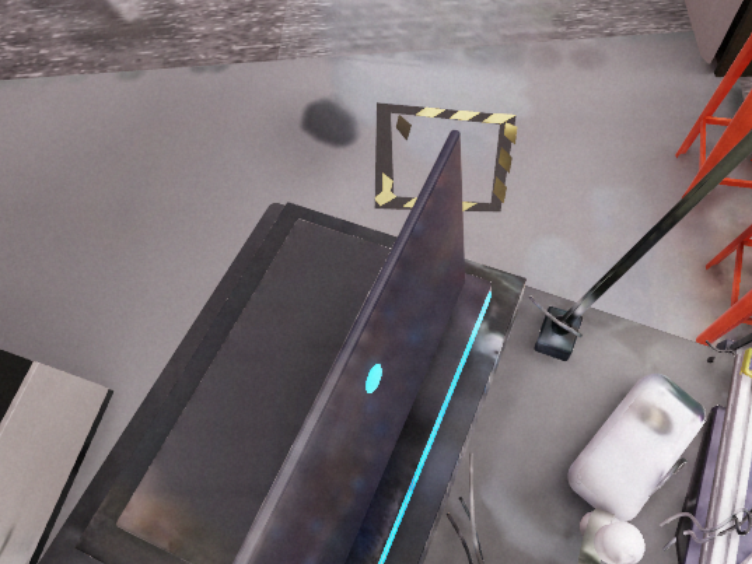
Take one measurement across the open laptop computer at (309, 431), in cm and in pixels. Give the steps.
True span ≈ 27.3 cm
Endpoints: (207, 370), (411, 492)
Span in the image = √((411 − 207)² + (492 − 370)²) = 238 px
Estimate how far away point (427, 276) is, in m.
0.397
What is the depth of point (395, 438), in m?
0.492
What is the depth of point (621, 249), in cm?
161.2
